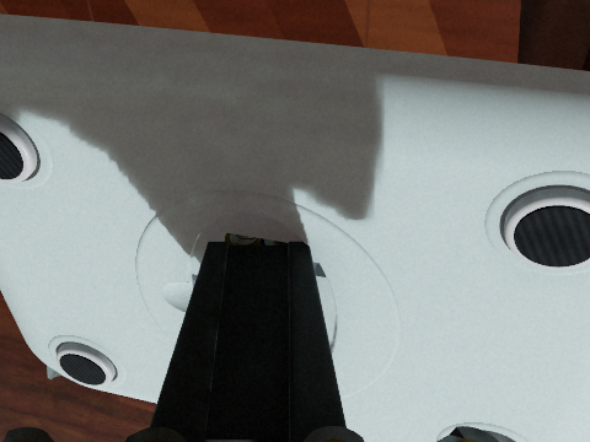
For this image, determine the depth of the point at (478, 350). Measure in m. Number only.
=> 0.161
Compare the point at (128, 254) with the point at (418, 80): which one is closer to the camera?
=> point at (418, 80)
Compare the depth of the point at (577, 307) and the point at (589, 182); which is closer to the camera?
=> point at (589, 182)
